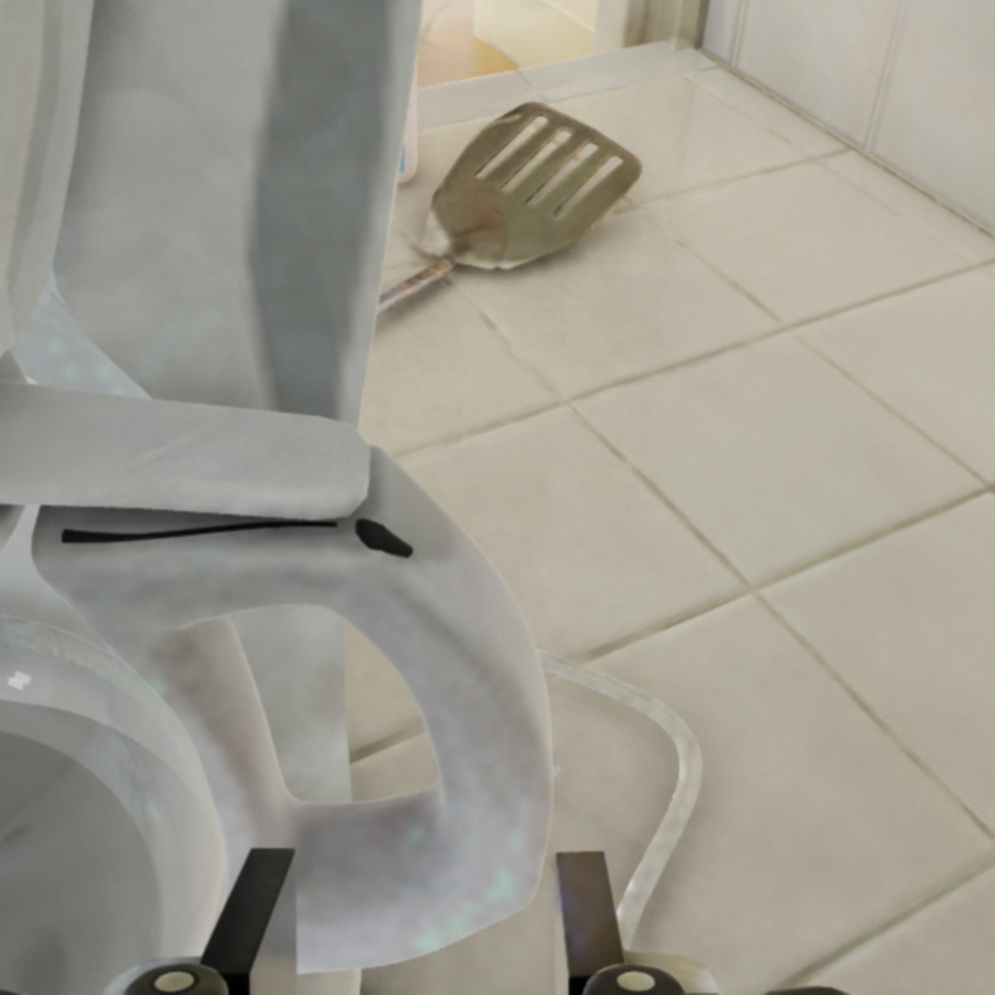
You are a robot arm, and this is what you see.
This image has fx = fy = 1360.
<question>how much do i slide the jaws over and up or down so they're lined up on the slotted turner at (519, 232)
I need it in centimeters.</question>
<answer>Right 2.0 cm and up 11.7 cm</answer>
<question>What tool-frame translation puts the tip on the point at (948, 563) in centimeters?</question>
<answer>Right 16.3 cm, up 0.0 cm and forward 26.0 cm</answer>
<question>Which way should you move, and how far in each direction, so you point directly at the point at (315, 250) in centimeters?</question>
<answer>Left 2.0 cm and up 10.0 cm</answer>
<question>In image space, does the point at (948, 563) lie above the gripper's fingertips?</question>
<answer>Yes</answer>
